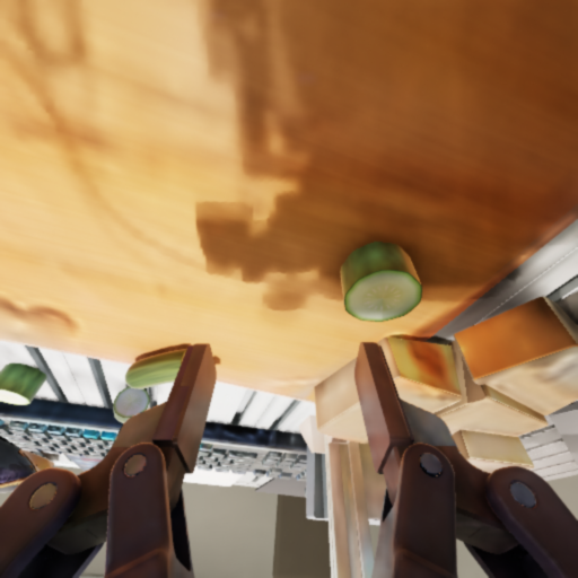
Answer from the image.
### The point at (33, 184) is it farther from camera than the rectangular block seen at (493, 353)?
Options: No | Yes
No

### Give the 3D distance separating the point at (181, 280) and the point at (33, 184).
Options: 7.3 centimetres | 23.4 centimetres | 4.1 centimetres | 13.1 centimetres
7.3 centimetres

### Work out how far the point at (287, 561) is from the camera's viewpoint.
Options: 108.3 centimetres | 21.9 centimetres | 63.6 centimetres | 37.3 centimetres
108.3 centimetres

### The point at (396, 367) and the point at (59, 568): which is further from the camera?
Options: the point at (59, 568) | the point at (396, 367)
the point at (396, 367)

### What distance is the point at (45, 338) from the camera at?
Options: 42.9 centimetres | 20.2 centimetres
20.2 centimetres

